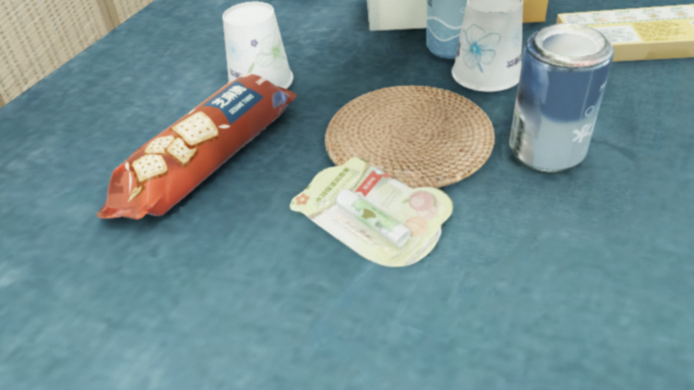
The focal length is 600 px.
Question: Tell me if the yellow flat box near column 686, row 29 is farther away than the green lip balm pack near column 352, row 190. Yes or no?
Answer: yes

Question: Estimate the distance that separates the white paper cup near column 495, row 23 and the green lip balm pack near column 352, row 190. Measure in centimetres. Just the number.
Answer: 21.9

Question: Depth estimate for the red biscuit pack near column 155, row 163, please. Measure in centimetres. Just the number.
Answer: 48.6

Question: distance from the brown woven coaster near column 412, row 127 to the yellow flat box near column 686, row 29, in centimetres? Just the number.
Answer: 32.2

